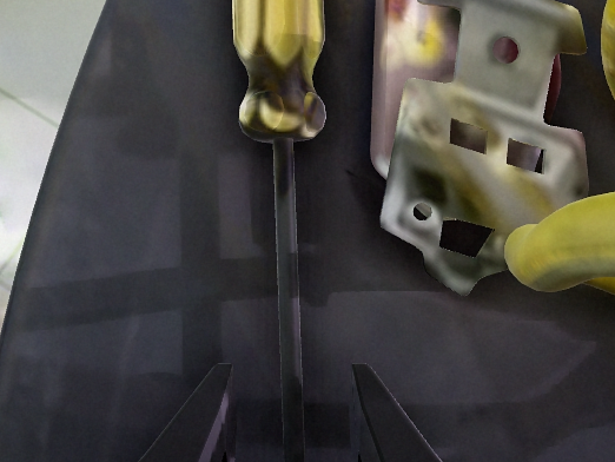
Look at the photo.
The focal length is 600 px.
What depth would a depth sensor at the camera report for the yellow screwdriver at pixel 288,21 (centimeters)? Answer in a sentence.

Its depth is about 11.0 cm.

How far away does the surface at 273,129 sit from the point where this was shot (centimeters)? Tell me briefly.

Approximately 11.2 cm.

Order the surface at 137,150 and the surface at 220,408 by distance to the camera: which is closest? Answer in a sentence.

The closer one is the surface at 220,408.

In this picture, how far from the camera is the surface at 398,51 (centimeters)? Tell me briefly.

About 12.2 cm.

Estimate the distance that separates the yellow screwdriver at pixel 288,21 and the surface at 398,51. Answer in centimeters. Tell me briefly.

roughly 2.5 cm

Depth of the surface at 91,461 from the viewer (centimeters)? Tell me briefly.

Estimated at 11.9 cm.

